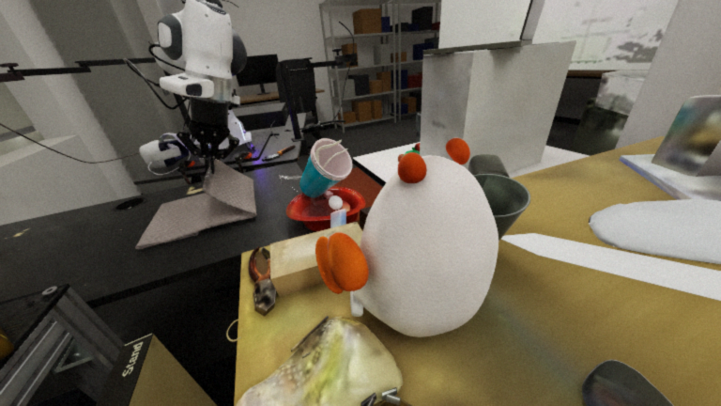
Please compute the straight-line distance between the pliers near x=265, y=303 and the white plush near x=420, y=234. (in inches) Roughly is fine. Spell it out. Ten inches.
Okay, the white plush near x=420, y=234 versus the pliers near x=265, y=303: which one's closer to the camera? The white plush.
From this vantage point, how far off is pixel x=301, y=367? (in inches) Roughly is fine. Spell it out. Eleven inches.
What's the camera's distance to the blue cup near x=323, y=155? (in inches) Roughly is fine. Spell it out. Twenty-three inches.
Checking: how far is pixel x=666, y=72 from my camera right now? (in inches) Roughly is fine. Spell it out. Thirty-one inches.
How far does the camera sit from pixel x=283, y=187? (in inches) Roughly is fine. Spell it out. Thirty-one inches.
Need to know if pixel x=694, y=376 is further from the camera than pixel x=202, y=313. Nope.
